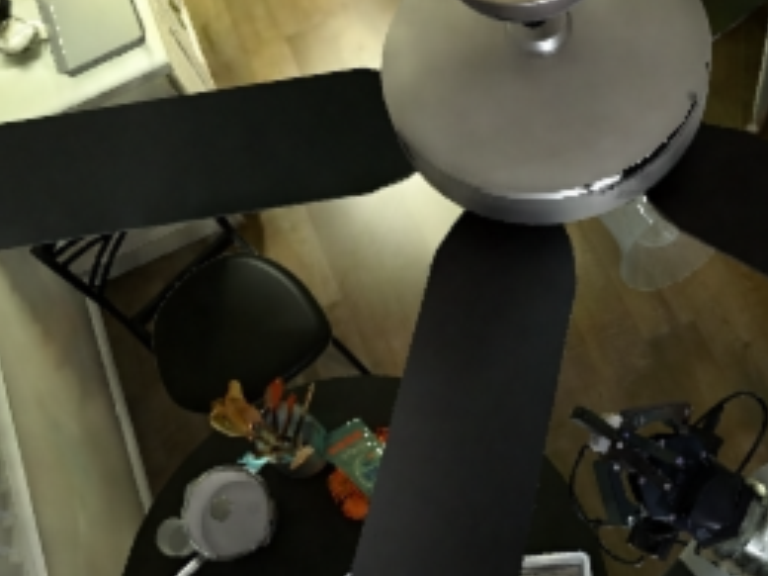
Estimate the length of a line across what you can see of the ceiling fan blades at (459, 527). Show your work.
Actual size ≈ 13.8 cm
Edges: (367, 509), (527, 541)
Size in the image = √((527 - 367)² + (541 - 509)²) = 163 px
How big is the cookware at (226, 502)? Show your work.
Actual size ≈ 19.6 cm
Edges: (226, 466), (226, 560)
Size in the image = 560 - 466 = 94 px
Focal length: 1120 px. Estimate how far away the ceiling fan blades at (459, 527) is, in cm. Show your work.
Distance = focal length · actual size / size in the image = 1120 · 13.8 / 163 = 94.8 cm
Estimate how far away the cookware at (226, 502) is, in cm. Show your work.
Distance = focal length · actual size / size in the image = 1120 · 19.6 / 94 = 233.5 cm
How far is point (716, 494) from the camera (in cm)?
98.0
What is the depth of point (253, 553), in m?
2.401
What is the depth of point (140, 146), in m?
1.181
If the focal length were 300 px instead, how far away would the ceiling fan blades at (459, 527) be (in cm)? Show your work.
Distance = focal length · actual size / size in the image = 300 · 13.8 / 163 = 25.4 cm
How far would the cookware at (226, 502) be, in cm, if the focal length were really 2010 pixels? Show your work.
Distance = focal length · actual size / size in the image = 2010 · 19.6 / 94 = 419.1 cm
